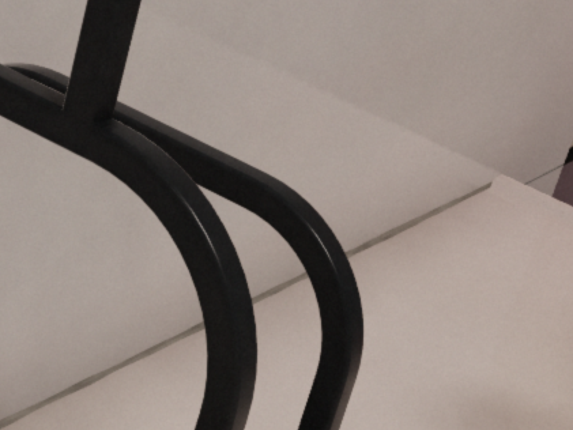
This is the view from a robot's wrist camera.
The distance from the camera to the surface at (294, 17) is 72.8 cm.
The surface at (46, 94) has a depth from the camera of 39.2 cm.
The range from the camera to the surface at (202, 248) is 37.2 cm.
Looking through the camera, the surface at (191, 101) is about 67.8 cm away.
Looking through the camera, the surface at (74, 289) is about 66.0 cm away.
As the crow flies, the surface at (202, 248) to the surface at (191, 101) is 31.2 cm.
